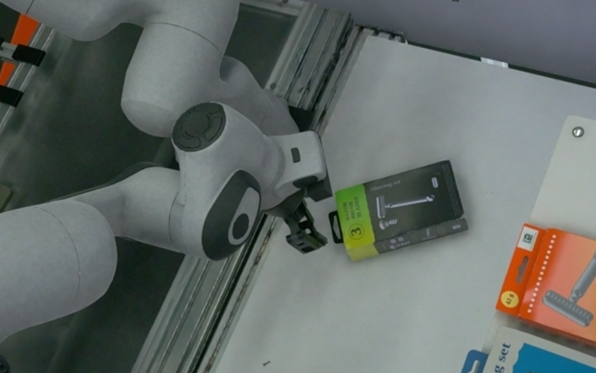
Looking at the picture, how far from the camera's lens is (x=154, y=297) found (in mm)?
1440

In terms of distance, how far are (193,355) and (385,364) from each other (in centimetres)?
30.5

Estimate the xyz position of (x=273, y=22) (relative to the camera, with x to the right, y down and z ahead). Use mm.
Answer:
(-43, -291, 1580)

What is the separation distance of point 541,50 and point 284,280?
0.54 m

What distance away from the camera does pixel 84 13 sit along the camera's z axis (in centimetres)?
109.1

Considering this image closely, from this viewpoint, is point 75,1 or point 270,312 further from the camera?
point 270,312

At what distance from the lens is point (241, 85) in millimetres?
1257

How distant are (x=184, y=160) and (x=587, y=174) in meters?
0.45

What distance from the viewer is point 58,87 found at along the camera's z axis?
166.0cm

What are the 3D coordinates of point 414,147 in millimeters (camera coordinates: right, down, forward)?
(185, -62, 1411)

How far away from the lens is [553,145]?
1346mm

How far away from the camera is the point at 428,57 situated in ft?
4.81

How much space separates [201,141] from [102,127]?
2.111ft

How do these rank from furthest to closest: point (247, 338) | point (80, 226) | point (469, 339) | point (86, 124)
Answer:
point (86, 124), point (247, 338), point (469, 339), point (80, 226)

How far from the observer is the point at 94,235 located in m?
0.84

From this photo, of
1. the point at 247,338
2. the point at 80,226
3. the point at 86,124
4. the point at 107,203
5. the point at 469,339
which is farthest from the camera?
the point at 86,124

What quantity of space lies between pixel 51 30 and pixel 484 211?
0.92 meters

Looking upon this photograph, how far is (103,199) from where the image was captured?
3.330 feet

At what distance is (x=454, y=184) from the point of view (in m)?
1.31

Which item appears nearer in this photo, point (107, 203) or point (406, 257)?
point (107, 203)

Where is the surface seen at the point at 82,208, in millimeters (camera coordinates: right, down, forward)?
(-209, 22, 866)

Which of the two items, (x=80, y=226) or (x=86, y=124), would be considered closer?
(x=80, y=226)

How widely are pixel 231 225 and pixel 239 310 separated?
1.359 ft
